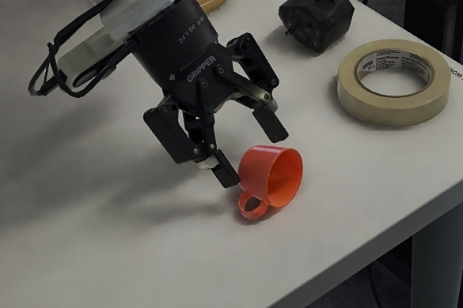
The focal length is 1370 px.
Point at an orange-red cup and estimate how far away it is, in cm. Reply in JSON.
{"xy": [257, 173], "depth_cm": 126.9}
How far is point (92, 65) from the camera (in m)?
1.286
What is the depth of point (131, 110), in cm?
140.4
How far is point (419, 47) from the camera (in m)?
1.434
